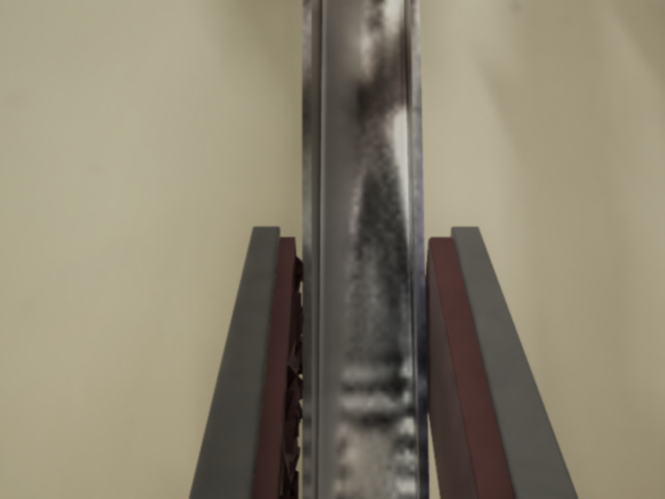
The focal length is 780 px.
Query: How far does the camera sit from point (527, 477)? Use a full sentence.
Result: Judging by eye, point (527, 477) is 6.6 centimetres from the camera.
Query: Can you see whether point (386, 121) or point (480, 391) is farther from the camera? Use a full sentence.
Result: For point (386, 121) versus point (480, 391), the deeper object is point (386, 121).
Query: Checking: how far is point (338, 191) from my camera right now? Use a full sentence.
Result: Point (338, 191) lies at roughly 11.3 centimetres from the camera.
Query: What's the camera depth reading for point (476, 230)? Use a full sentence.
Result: From where the picture was taken, point (476, 230) is about 9.9 centimetres away.
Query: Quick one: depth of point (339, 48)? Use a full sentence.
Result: From the lens, point (339, 48) is about 11.9 centimetres away.
